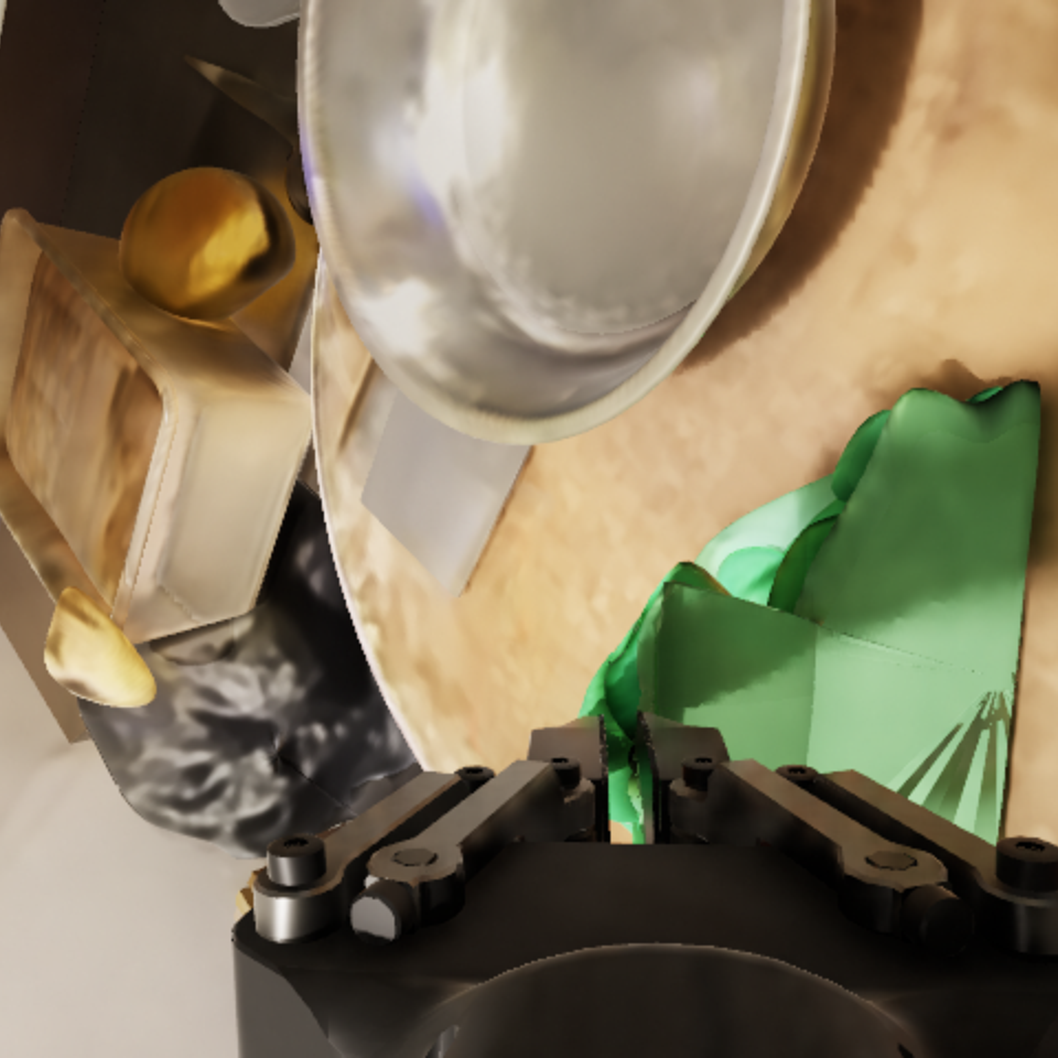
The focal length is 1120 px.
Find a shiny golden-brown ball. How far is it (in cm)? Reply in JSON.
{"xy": [168, 254], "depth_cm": 56.3}
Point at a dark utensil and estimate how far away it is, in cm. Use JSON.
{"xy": [287, 117], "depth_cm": 56.6}
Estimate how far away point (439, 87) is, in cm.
38.9
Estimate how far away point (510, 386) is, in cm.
33.8
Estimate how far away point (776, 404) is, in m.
0.332
